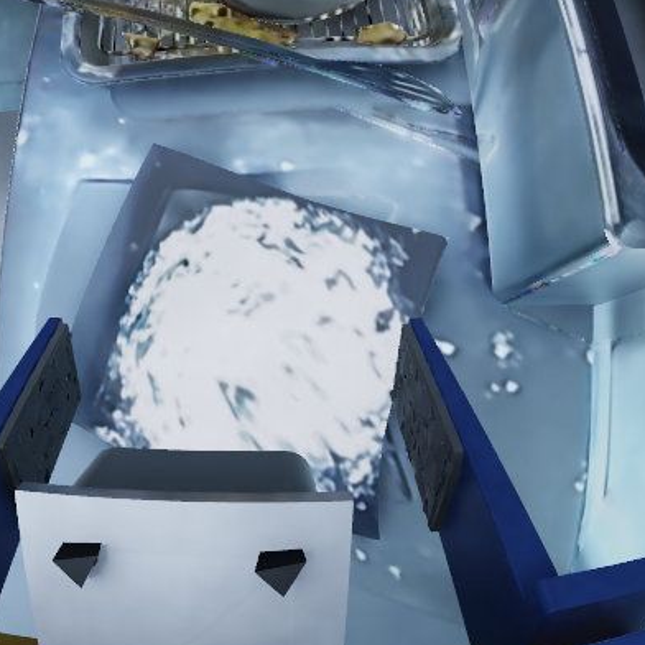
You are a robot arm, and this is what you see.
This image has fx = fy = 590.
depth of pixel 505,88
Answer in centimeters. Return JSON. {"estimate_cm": 34.4}
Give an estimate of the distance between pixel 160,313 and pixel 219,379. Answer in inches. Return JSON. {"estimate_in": 2.2}
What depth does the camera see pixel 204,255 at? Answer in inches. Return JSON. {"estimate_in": 13.9}
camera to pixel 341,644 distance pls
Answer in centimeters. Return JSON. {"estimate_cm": 4.6}
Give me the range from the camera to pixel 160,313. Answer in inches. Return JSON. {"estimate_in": 13.5}
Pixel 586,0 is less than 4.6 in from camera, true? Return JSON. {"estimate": false}
